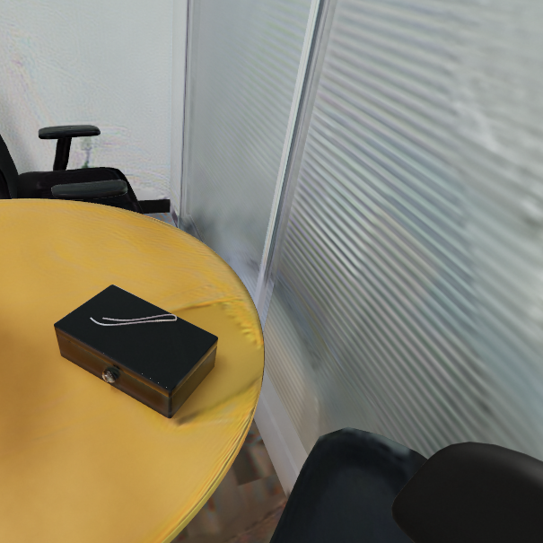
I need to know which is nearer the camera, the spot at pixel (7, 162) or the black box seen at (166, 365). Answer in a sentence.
The nearer one is the black box seen at (166, 365).

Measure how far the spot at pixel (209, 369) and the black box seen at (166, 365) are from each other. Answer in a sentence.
It comes to 11.1 cm.

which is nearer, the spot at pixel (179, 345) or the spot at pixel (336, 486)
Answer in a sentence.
The spot at pixel (336, 486) is closer.

